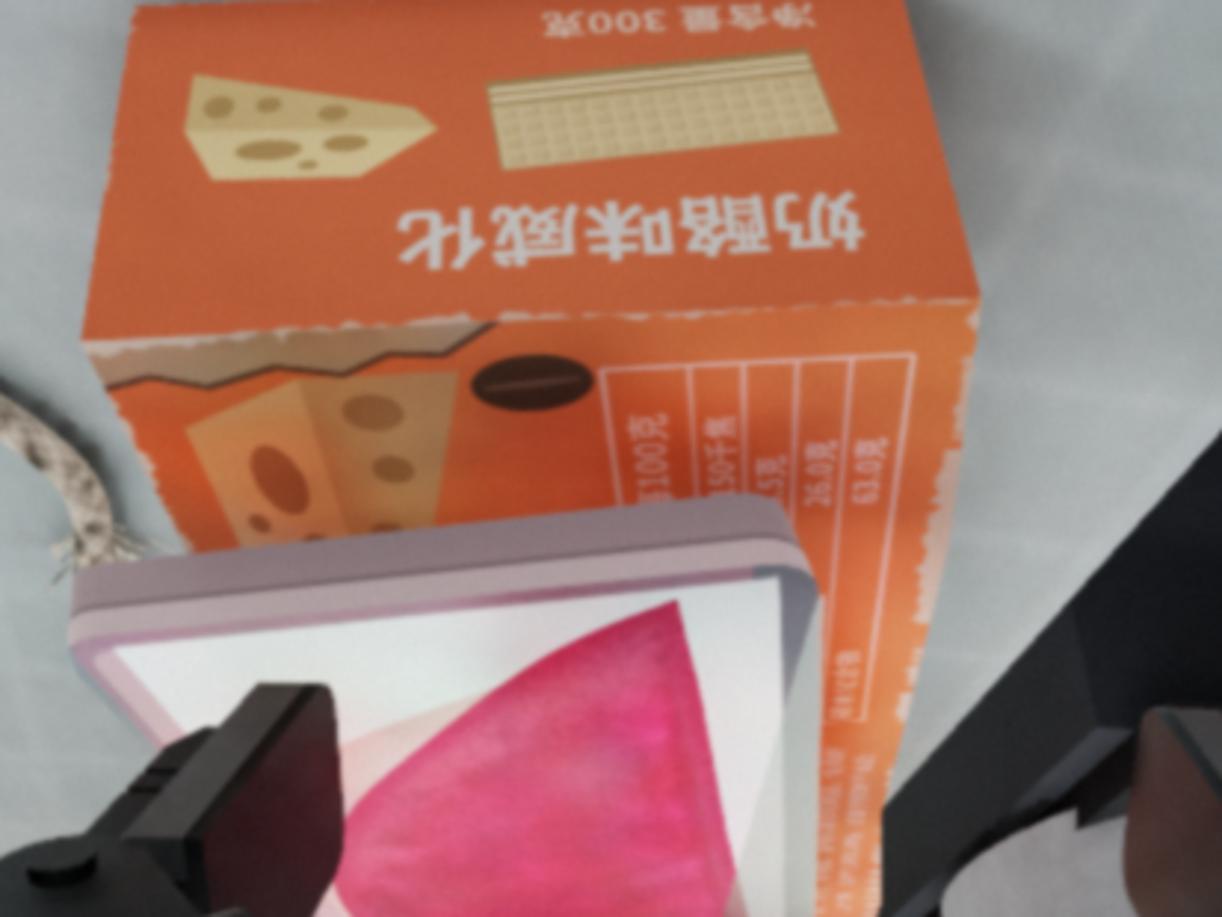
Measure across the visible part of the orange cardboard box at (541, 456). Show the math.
True span ≈ 8.7 cm
Edge pixels: (110, 399), (952, 512)
Span in pixels = √((952 − 110)² + (512 − 399)²) = 850 px
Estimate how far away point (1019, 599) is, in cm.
26.5
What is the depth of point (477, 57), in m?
0.15
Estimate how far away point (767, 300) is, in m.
0.13
